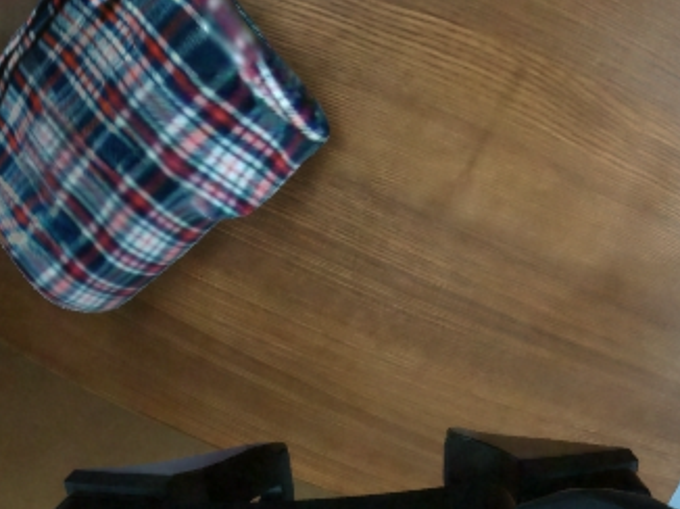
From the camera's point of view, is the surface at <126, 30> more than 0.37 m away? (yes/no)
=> No
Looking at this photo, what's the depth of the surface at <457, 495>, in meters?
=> Looks like 0.069 m.
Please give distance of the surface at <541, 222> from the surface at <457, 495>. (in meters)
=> My estimate is 0.252 m.
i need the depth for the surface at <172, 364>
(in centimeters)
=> Estimated at 42.6 cm.
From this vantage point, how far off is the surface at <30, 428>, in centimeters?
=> It's about 42.9 cm away.
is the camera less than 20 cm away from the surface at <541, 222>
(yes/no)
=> No
